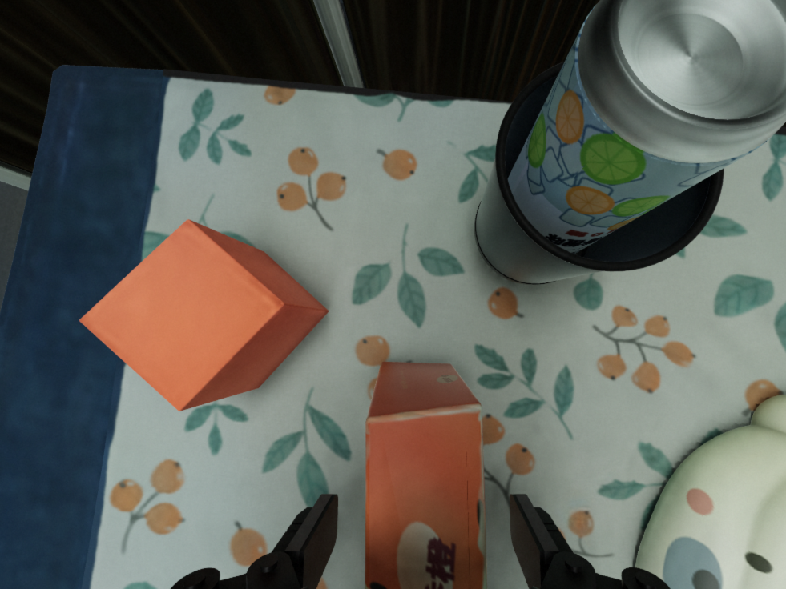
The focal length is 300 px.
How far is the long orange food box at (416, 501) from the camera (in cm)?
12.0
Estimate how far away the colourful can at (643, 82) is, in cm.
7.6
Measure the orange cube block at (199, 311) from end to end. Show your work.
True span ≈ 9.2 cm
Edge pixels: (143, 260), (270, 376)
Span in pixels = √((270 - 143)² + (376 - 260)²) = 172 px
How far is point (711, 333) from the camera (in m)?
0.207
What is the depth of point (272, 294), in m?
0.144
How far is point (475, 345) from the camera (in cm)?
20.6
